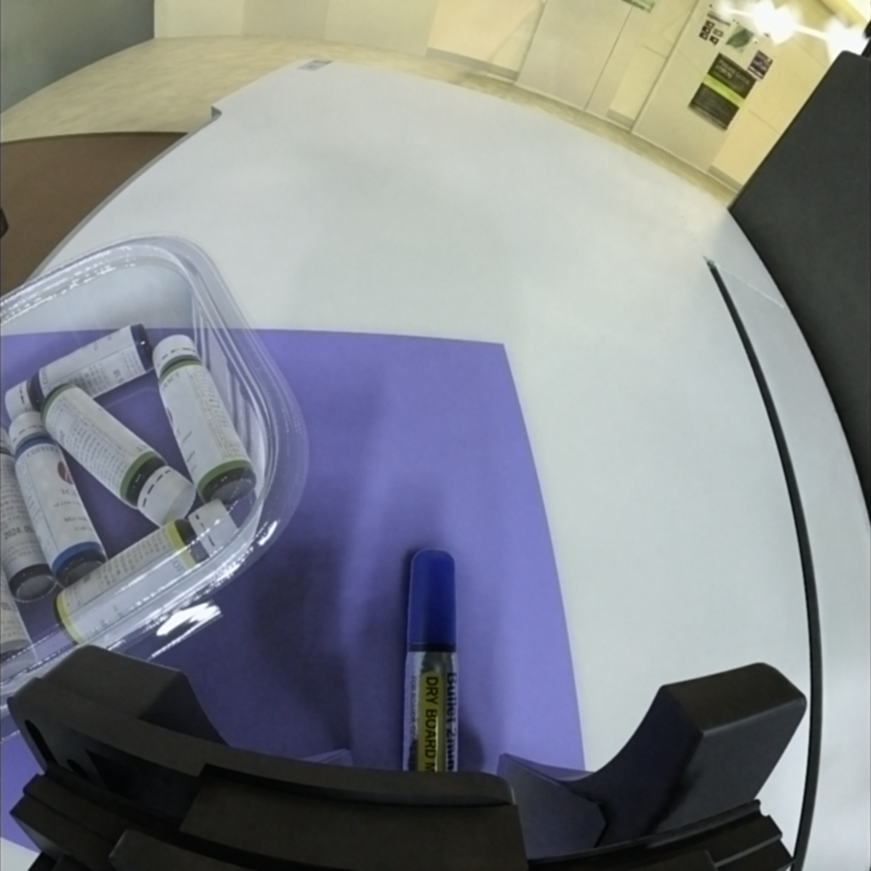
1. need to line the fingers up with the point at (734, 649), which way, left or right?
Right!
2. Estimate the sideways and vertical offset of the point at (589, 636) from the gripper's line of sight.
Move 7.2 cm to the right and 1.8 cm up to align with the point at (589, 636).
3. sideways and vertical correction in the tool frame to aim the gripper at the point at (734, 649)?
To center the point at (734, 649) on the tool axis, the gripper moves 17.1 cm to the right and 1.3 cm down.
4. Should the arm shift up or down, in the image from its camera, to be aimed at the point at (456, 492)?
Direction: up.
